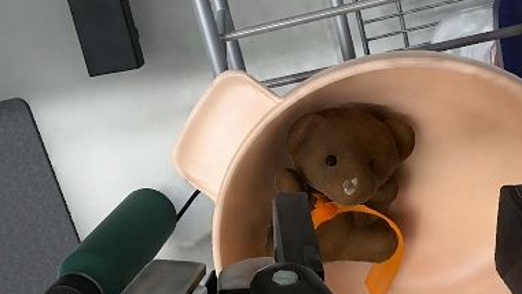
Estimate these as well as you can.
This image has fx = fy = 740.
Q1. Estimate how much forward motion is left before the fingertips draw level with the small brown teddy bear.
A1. 5.8 centimetres

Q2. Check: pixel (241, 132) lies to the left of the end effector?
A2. Yes

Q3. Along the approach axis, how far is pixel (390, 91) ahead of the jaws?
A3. 8.6 centimetres

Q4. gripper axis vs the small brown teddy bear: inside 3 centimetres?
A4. Yes

